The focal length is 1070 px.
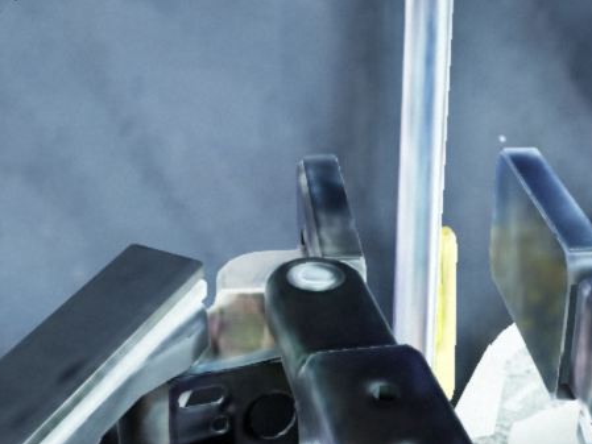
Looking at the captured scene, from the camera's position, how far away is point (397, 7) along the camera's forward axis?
191 mm

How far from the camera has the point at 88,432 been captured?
0.10 m

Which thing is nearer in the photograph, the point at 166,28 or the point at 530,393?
the point at 166,28

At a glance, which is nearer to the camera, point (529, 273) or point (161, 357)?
point (161, 357)

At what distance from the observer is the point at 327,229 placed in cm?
14.3

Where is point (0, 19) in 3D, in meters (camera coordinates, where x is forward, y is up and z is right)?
(0.185, 0.036, -0.052)

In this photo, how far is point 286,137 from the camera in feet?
0.66

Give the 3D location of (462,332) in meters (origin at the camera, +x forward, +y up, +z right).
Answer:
(0.217, -0.022, 0.033)

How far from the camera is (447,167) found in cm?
20.7

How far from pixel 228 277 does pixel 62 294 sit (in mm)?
69

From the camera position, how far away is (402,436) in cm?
9.3

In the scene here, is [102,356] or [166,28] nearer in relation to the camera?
[102,356]

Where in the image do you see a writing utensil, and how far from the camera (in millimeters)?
[423,34], 180 millimeters

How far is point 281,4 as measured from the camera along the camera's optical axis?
7.39 inches

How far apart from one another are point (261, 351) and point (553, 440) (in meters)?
0.12

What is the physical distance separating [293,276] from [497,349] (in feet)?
0.33

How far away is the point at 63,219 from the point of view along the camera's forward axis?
0.20 meters
